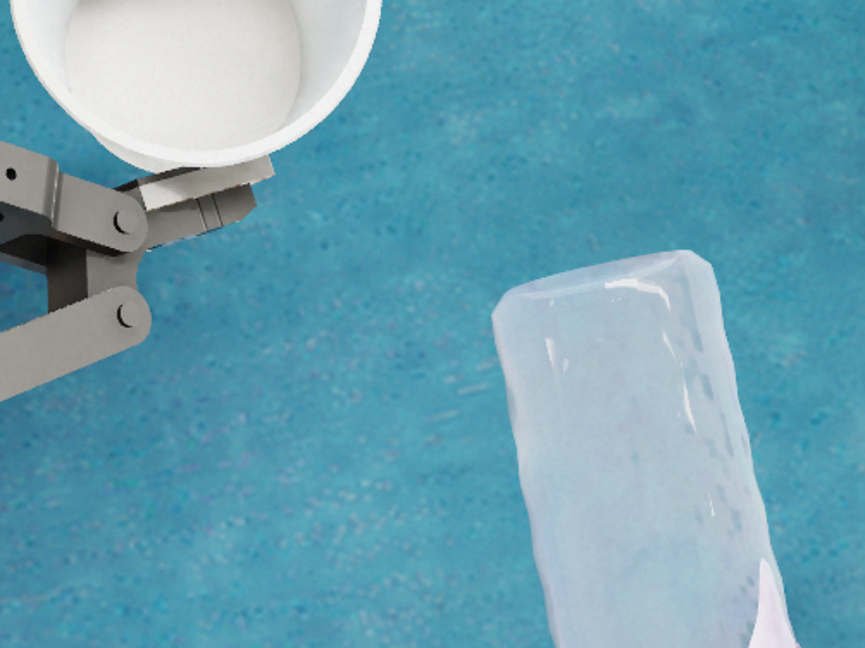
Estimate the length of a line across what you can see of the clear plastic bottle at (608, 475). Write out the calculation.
True size ≈ 5.5 cm
Edge pixels: (523, 494), (749, 444)
Size in pixels = √((749 − 523)² + (494 − 444)²) = 231 px
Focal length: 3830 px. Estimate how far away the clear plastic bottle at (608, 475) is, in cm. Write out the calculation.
Distance from the camera = focal length × true size / size in pixels = 3830 × 5.5 / 231 = 91.2 cm
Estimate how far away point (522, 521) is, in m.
0.947
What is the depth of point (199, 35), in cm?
84.6
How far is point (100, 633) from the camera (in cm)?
93.9
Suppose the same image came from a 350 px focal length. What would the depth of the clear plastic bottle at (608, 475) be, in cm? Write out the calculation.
Distance from the camera = focal length × true size / size in pixels = 350 × 5.5 / 231 = 8.3 cm
